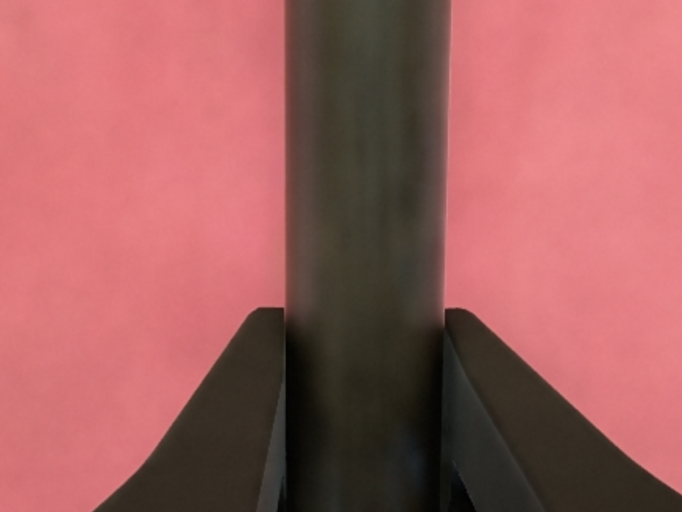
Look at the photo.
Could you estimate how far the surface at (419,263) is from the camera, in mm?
84 mm

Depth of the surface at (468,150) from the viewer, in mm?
122 mm

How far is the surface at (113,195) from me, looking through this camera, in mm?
122 mm

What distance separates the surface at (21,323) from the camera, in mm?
125 mm

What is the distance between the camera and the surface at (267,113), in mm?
120 mm

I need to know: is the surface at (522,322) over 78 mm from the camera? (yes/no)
yes

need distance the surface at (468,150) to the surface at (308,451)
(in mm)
48 mm

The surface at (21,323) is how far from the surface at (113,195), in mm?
20 mm

